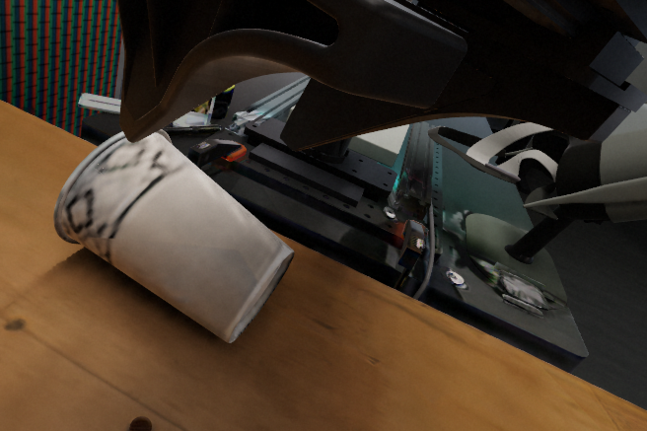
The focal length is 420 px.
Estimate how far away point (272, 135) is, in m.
0.537
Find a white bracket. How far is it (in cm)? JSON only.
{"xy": [112, 107], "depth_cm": 54.3}
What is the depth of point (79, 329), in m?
0.183
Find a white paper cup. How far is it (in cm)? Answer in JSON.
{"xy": [207, 282], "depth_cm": 17.4}
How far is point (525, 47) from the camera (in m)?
0.091
